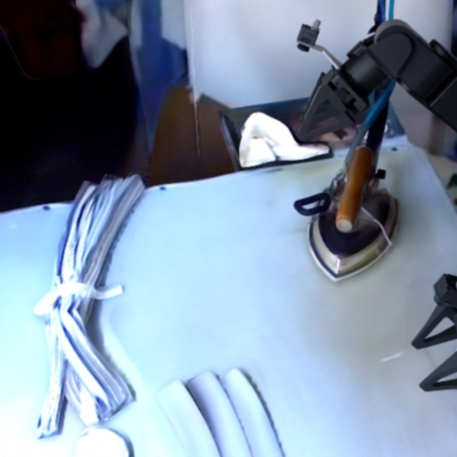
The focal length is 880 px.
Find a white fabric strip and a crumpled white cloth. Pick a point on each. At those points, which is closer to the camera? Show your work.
White fabric strip: at (262, 453), depth ≈ 107.4 cm
Crumpled white cloth: at (260, 133), depth ≈ 151.5 cm
Depths: 107.4 < 151.5
Closer to the camera: white fabric strip
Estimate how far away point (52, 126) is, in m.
2.171
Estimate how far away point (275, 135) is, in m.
1.513
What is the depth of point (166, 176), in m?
2.007
